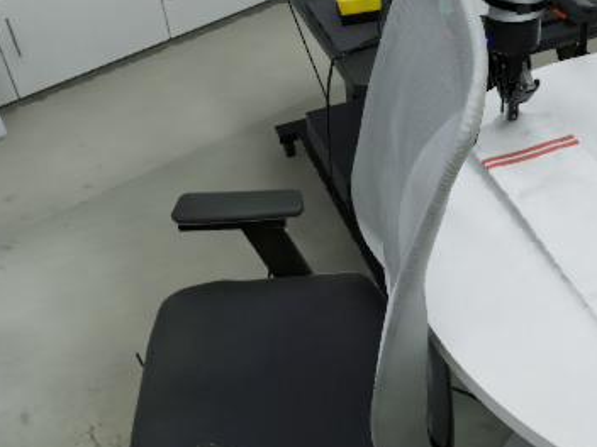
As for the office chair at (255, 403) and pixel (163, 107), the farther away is pixel (163, 107).
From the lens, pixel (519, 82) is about 1.2 meters away.
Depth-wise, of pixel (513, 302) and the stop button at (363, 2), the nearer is pixel (513, 302).
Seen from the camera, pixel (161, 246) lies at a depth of 2.3 meters.
